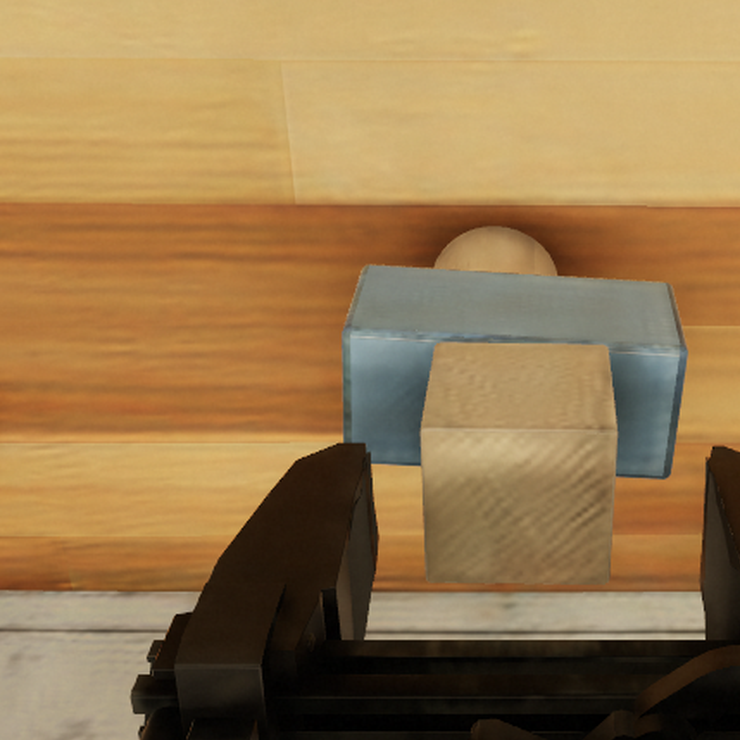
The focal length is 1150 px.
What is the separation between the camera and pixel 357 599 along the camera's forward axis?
17.2 cm

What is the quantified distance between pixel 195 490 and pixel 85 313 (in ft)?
0.171

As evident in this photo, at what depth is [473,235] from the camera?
9.68 inches

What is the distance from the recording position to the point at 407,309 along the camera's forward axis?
206 mm

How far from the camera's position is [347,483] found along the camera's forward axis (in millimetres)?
175

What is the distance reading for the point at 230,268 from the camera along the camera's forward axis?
0.262 meters

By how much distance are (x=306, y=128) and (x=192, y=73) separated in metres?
0.025

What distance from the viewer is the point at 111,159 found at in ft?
0.832

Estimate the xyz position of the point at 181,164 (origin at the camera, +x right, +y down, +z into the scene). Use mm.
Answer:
(-39, -44, 252)

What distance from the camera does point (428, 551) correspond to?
0.605 feet

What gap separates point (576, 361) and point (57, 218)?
0.129 meters

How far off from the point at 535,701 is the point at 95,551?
187 mm

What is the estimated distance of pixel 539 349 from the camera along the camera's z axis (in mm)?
193

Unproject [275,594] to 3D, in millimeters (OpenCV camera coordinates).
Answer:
(-11, 28, 151)

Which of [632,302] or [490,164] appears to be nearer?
[632,302]

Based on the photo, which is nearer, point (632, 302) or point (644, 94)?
point (632, 302)
